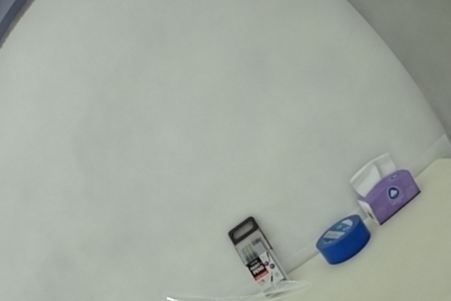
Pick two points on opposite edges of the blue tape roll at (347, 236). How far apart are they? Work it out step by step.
True size: about 11.3 cm
Opposite edges: (322, 256), (365, 224)
Size in the image = sqrt((365 - 322)^2 + (256 - 224)^2) = 54 px
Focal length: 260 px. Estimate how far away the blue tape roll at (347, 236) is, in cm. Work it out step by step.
Distance from the camera = focal length * true size / size in the image = 260 * 11.3 / 54 = 54.4 cm
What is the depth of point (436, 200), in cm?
43.5
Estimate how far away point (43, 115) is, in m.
0.714
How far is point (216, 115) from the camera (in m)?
0.654
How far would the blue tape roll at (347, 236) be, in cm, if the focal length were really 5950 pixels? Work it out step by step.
Distance from the camera = focal length * true size / size in the image = 5950 * 11.3 / 54 = 1245.1 cm
